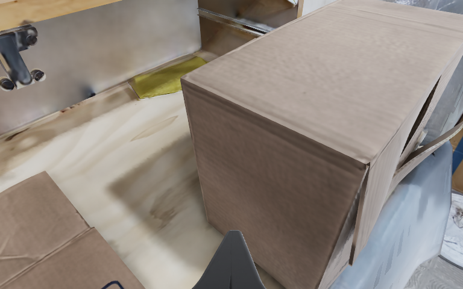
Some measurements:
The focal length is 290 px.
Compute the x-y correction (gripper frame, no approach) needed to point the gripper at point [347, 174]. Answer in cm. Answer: 6.6 to the right / 1.4 down
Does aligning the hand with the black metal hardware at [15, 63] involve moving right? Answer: no
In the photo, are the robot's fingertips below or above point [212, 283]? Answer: above
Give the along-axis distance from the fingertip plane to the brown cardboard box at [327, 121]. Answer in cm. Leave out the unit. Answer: 10.2
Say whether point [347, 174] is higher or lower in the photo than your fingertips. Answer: higher
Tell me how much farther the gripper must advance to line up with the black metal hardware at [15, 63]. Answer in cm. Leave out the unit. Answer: 17.2
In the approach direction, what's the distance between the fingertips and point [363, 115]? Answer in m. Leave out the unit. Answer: 0.109
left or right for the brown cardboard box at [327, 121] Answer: right
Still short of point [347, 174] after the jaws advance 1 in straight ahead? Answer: yes
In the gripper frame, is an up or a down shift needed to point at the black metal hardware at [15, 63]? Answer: up
